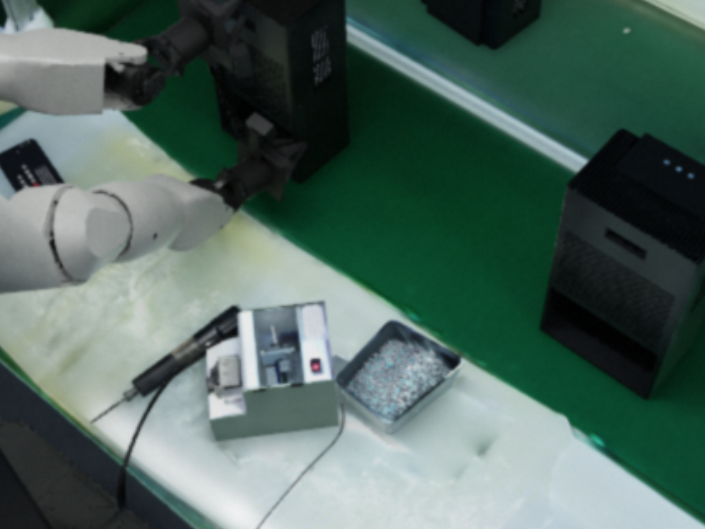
(1) What depth does the camera see the black housing at column 639, row 204 at? Reply in plain English.
Solution: From where the picture was taken, the black housing at column 639, row 204 is about 1.42 m away.
(2) What's the z-distance of the point at column 344, row 28 from the camera? Reply in plain English.
Solution: The point at column 344, row 28 lies at roughly 1.74 m from the camera.
(3) Which is nearer to the camera, would you say: the point at column 684, row 40 or the point at column 681, row 488? Reply in plain English.
Solution: Of the point at column 684, row 40 and the point at column 681, row 488, the one in front from the camera's view is the point at column 681, row 488.
(4) Am I right that the grey screw feeder at column 255, row 352 is closer to the camera than the point at column 435, row 42, or not?
Solution: Yep
(5) Would you say the point at column 425, row 15 or the point at column 260, row 47 is farther from the camera? Reply in plain English.
Solution: Seen from the camera, of the point at column 425, row 15 and the point at column 260, row 47 the further one is the point at column 425, row 15.
(6) The point at column 411, row 286 — depth? Reply in plain English.
Solution: Measured from the camera, the point at column 411, row 286 is 1.79 m away.
(7) What is the Euclidean distance between the grey screw feeder at column 255, row 352 and the black housing at column 639, row 204? Reply in plain English.
Solution: The real-world distance between the grey screw feeder at column 255, row 352 and the black housing at column 639, row 204 is approximately 0.54 m.
(8) I want to know how far the point at column 344, row 28 is from the point at column 681, row 488. Reply in plain English.
Solution: Measured point to point, the point at column 344, row 28 and the point at column 681, row 488 are 0.84 m apart.
